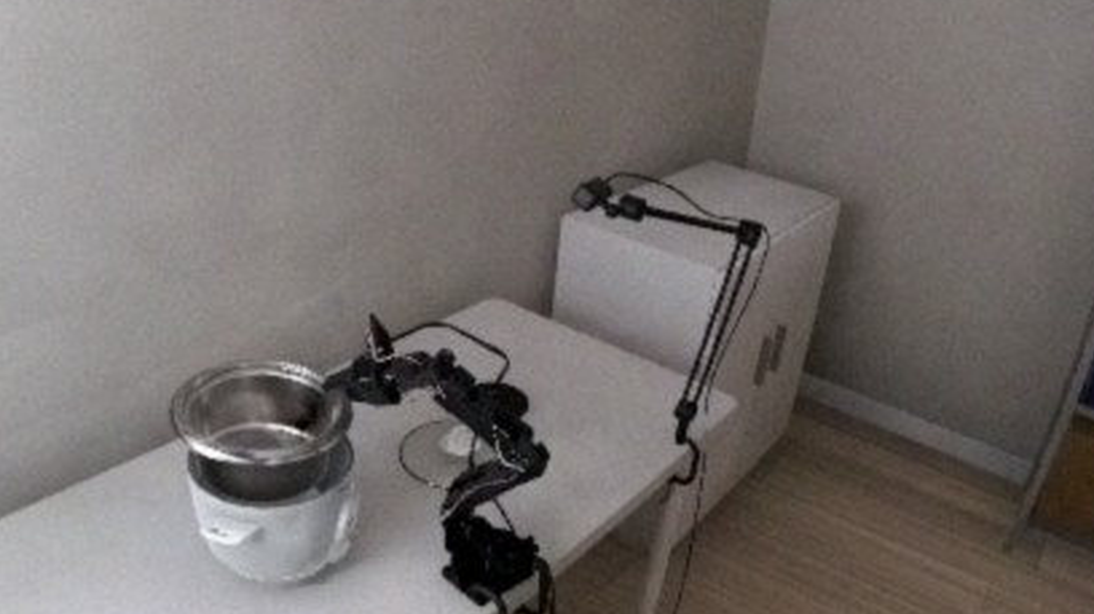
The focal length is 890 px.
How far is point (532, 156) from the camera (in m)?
1.982
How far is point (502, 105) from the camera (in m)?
1.841
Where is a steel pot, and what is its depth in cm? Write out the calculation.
Position in the image: (272, 422)
Endpoints: (174, 431), (345, 431)
Size in the image = 345 - 174 = 171 px
True size ≈ 20.4 cm
Distance from the camera = focal length × true size / size in the image = 890 × 20.4 / 171 = 106.2 cm
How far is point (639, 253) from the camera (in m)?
2.004
